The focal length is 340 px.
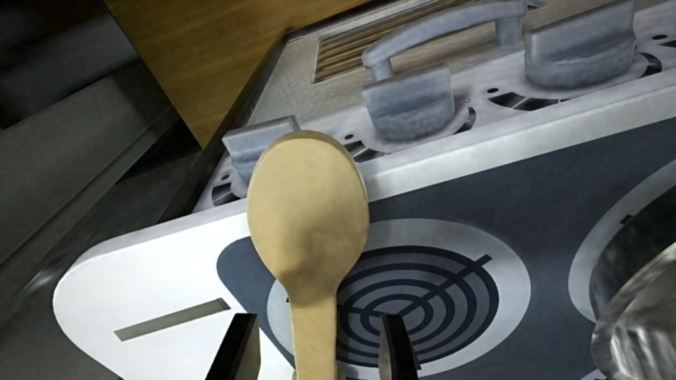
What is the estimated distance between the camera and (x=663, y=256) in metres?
0.094

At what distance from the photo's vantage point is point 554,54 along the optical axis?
13.9 cm

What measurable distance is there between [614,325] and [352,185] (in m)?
0.101

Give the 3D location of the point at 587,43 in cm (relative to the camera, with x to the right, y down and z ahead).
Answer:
(10.2, -6.0, 13.7)

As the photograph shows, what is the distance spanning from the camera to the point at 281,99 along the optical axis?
0.268 metres

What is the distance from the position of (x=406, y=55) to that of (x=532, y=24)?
8.3cm

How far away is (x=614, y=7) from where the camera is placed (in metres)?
0.131

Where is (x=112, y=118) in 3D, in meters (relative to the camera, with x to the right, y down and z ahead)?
(-0.415, -0.132, 0.620)

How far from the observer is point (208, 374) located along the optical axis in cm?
8.4

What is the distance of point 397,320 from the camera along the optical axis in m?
0.104

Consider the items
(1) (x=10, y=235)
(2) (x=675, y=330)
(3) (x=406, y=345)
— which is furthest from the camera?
(1) (x=10, y=235)

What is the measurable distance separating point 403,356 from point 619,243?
0.289 feet

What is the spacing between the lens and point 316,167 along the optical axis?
0.099 metres

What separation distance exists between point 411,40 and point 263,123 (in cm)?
10.4

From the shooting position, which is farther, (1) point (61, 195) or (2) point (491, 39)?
(1) point (61, 195)

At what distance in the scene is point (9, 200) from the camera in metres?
0.420

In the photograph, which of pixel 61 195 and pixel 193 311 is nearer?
pixel 193 311

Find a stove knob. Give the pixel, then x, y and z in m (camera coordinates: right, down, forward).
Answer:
(550,52), at (0.088, -0.057, 0.139)

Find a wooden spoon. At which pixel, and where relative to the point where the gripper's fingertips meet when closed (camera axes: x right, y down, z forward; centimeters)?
(296, 201), offset (-0.6, -4.5, -0.8)
